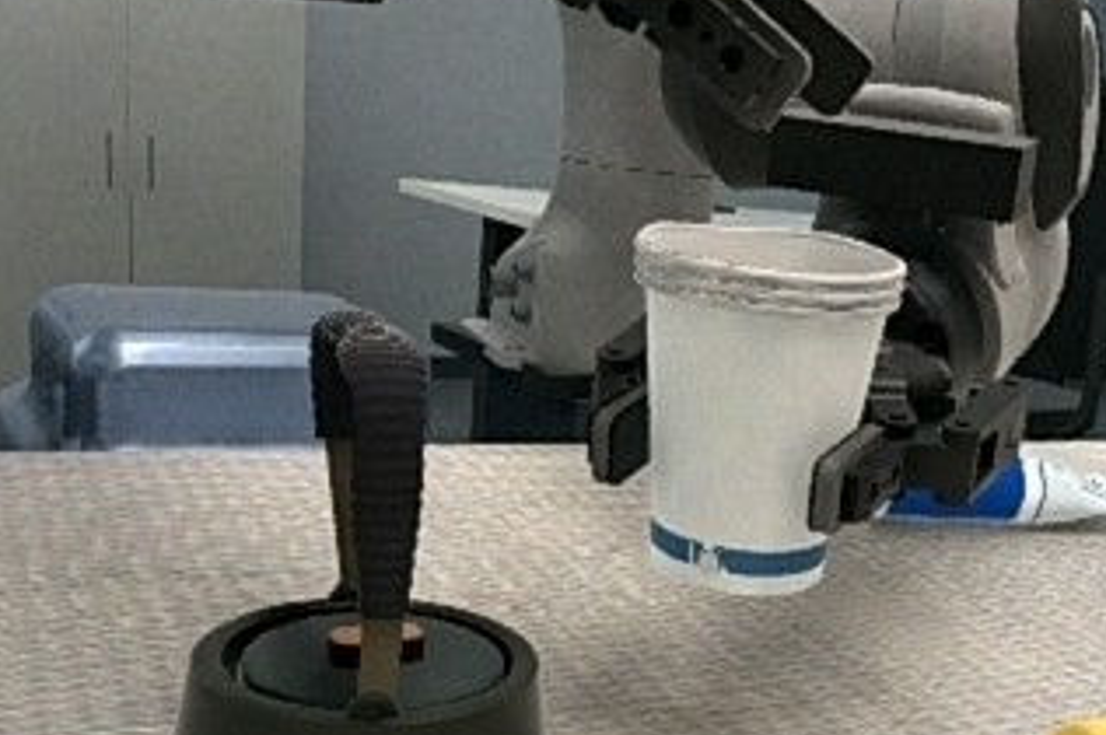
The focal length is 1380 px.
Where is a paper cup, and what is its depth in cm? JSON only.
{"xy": [782, 250], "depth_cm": 41.7}
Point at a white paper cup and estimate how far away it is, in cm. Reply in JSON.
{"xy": [733, 456], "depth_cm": 37.9}
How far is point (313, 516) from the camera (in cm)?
60.0
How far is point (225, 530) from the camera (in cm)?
56.9
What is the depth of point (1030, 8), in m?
0.523
